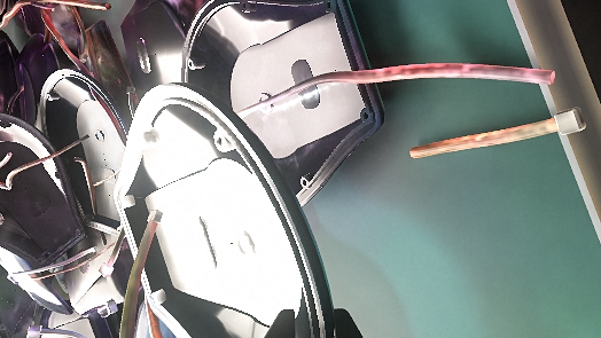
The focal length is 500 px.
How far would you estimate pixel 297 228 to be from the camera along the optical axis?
9.8 cm

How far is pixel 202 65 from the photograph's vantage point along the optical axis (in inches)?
9.29

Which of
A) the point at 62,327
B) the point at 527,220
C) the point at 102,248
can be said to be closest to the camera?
the point at 527,220

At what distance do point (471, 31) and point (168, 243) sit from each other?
0.421 ft

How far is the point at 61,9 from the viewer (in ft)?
1.278

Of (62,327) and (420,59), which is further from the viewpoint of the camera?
(62,327)

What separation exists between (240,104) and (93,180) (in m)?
0.189

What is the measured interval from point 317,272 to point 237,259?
58 millimetres

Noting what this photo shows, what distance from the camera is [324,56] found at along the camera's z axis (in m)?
0.187

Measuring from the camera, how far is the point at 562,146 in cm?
13.0

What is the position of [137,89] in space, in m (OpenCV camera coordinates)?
(-0.114, -0.055, 0.350)

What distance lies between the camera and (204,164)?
0.487 feet

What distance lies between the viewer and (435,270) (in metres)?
0.179

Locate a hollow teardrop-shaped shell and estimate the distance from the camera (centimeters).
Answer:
(239, 210), 14.2 centimeters

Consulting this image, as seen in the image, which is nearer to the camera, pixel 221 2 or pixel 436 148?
pixel 436 148

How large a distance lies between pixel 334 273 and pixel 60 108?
245mm

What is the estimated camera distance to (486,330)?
168 millimetres

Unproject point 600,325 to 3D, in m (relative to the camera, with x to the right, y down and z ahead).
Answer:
(0.083, 0.044, 0.136)
